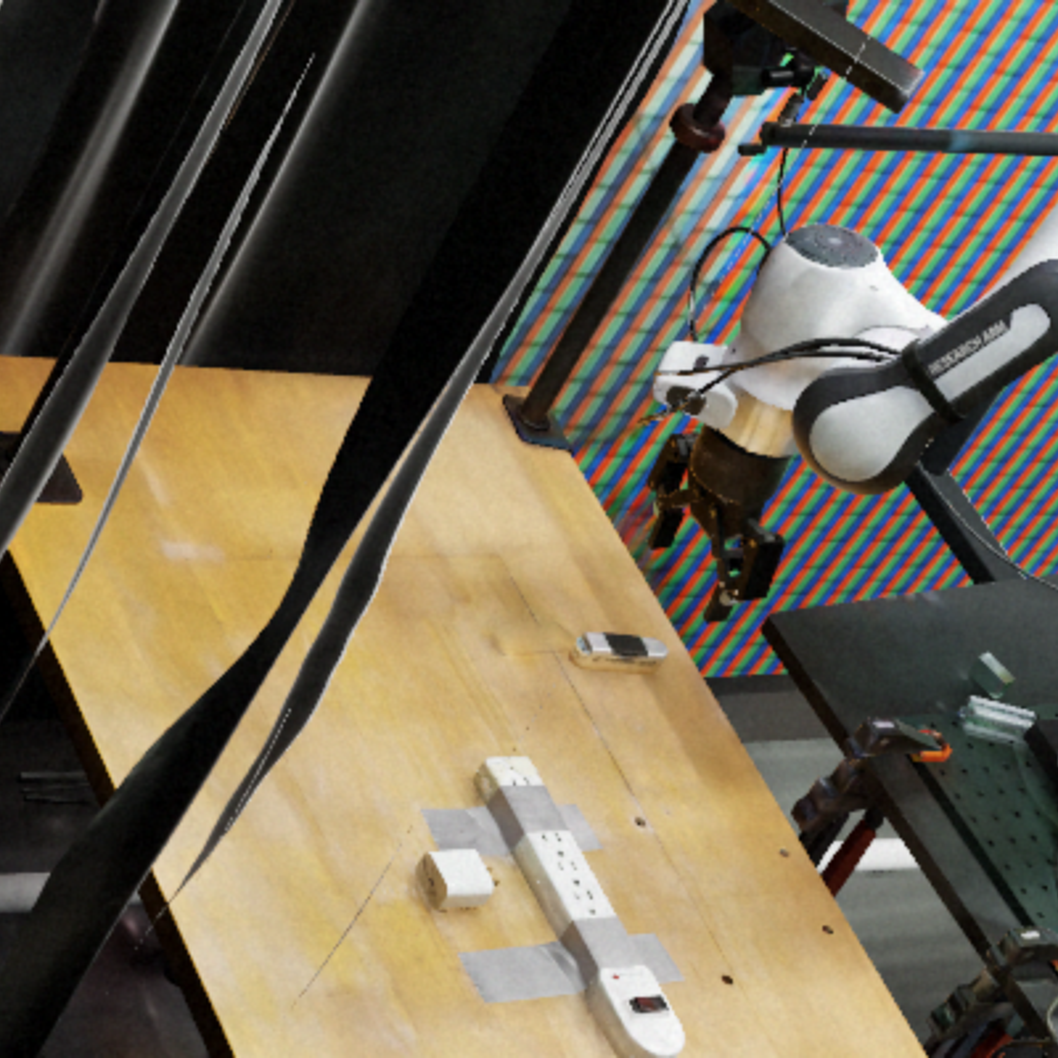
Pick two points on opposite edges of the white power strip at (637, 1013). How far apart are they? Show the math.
Actual size ≈ 5.4 cm
Endpoints: (603, 1033), (666, 997)
Size in the image = √((666 - 603)² + (1033 - 997)²) = 73 px
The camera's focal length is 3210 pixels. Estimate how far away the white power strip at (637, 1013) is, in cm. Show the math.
Depth = focal length · actual size / size in the image = 3210 · 5.4 / 73 = 237.5 cm
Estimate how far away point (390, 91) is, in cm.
264.4
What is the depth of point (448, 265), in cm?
188.2
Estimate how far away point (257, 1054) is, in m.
2.185
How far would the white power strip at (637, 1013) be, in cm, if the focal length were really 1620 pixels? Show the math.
Depth = focal length · actual size / size in the image = 1620 · 5.4 / 73 = 119.8 cm
